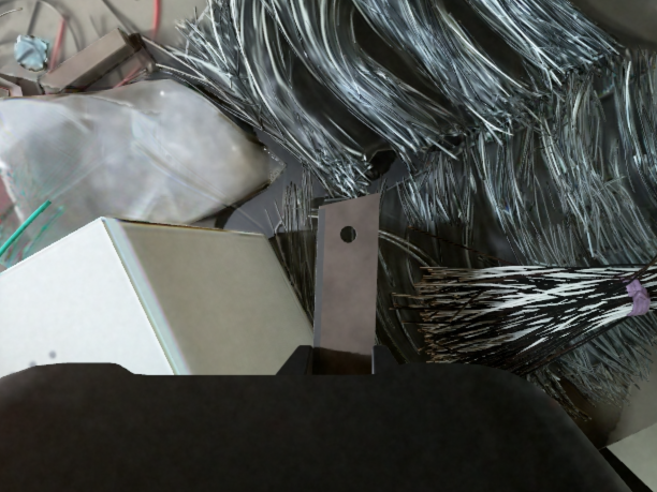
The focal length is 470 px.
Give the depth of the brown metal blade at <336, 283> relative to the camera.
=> 0.140 m
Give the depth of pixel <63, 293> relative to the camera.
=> 0.201 m
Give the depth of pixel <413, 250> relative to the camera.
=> 0.412 m
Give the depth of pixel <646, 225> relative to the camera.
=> 0.376 m
